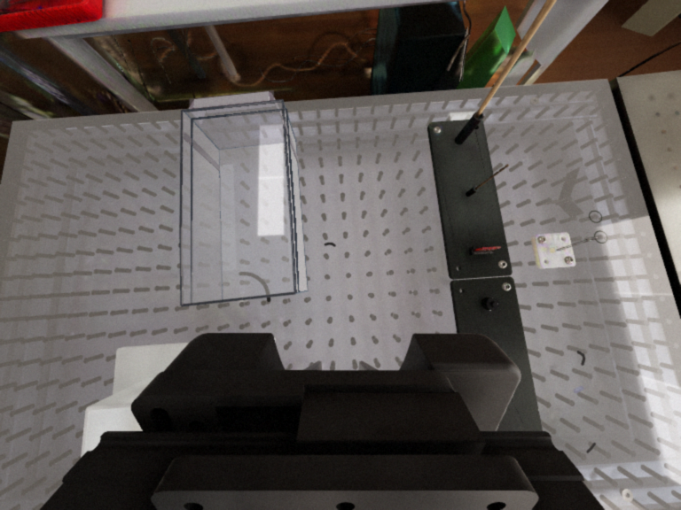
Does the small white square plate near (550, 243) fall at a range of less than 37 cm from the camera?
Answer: Yes.
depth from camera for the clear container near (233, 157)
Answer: Close to 26.0 cm.
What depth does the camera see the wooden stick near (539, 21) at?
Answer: It's 14.3 cm away.
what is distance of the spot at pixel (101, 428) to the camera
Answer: Depth: 17.7 cm.
